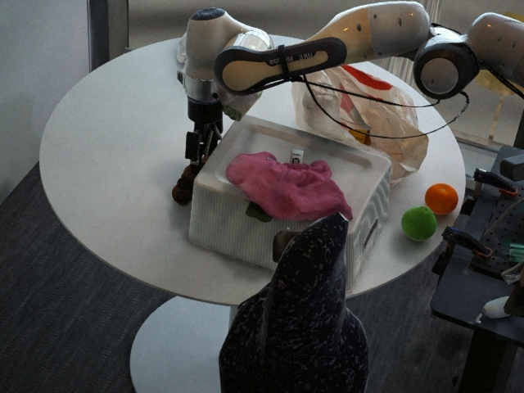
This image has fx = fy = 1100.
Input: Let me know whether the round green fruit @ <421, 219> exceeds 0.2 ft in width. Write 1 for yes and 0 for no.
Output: 1
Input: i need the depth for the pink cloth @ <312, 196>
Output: 7.2 ft
